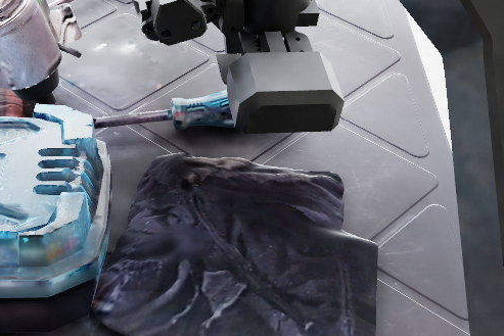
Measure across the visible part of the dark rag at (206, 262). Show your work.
True size ~ 15.4 cm
Endpoints: (111, 253), (377, 279)
Size in pixels = sqrt((377 - 111)**2 + (279 - 253)**2) = 267 px
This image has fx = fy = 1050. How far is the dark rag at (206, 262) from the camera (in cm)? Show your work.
Depth = focal length * true size / size in pixels = 1050 * 15.4 / 267 = 60.6 cm
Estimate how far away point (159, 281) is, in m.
0.591
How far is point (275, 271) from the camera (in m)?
0.594
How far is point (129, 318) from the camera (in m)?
0.579
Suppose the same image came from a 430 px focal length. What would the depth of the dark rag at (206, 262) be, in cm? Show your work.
Depth = focal length * true size / size in pixels = 430 * 15.4 / 267 = 24.8 cm
